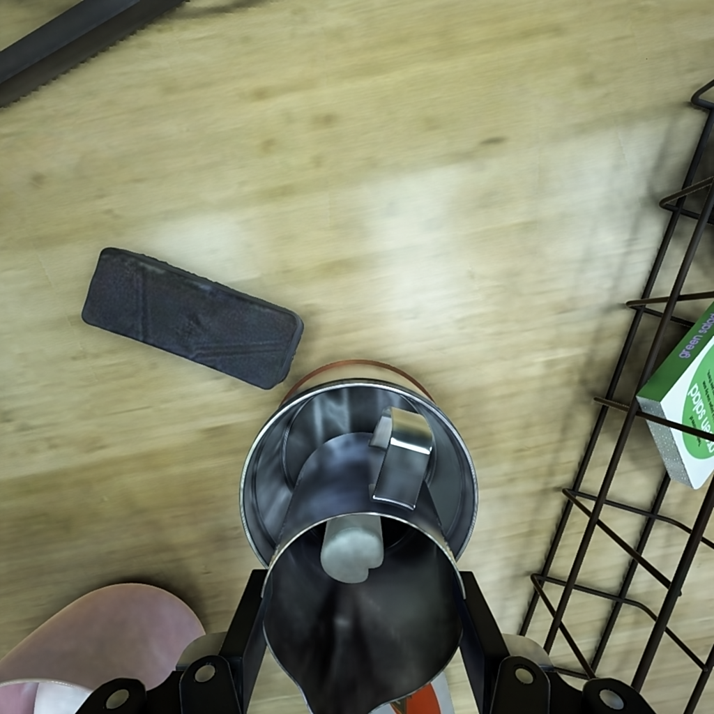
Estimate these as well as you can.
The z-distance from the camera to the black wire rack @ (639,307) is 252 mm.
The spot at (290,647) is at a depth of 137 mm.
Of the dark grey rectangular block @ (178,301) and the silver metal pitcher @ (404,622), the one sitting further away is the dark grey rectangular block.
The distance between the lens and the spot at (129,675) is 200 mm.
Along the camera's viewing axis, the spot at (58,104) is 243 mm out.
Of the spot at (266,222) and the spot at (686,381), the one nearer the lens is the spot at (686,381).
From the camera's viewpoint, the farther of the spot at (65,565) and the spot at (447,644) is the spot at (65,565).
